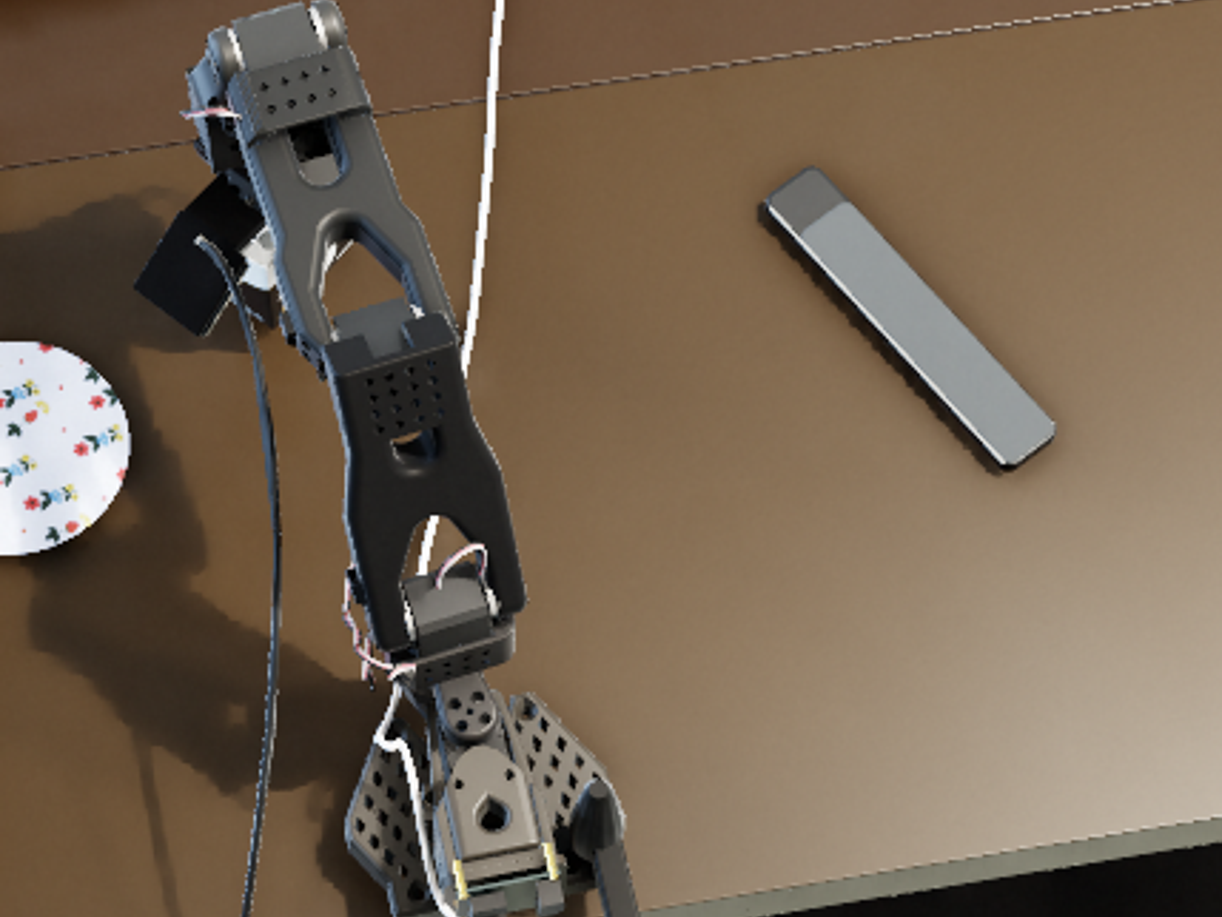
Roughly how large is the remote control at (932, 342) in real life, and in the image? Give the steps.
Physical size ≈ 16.8 cm
Endpoints: (784, 182), (1036, 455)
Size in the image = √((1036 − 784)² + (455 − 182)²) = 372 px
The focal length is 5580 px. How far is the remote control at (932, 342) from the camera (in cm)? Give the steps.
Distance = focal length × physical size / size in the image = 5580 × 16.8 / 372 = 252.0 cm
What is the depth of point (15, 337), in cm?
241.0
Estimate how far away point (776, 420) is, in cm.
241.8
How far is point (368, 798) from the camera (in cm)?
230.9
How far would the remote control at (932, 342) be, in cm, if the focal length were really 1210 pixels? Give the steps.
Distance = focal length × physical size / size in the image = 1210 × 16.8 / 372 = 54.6 cm
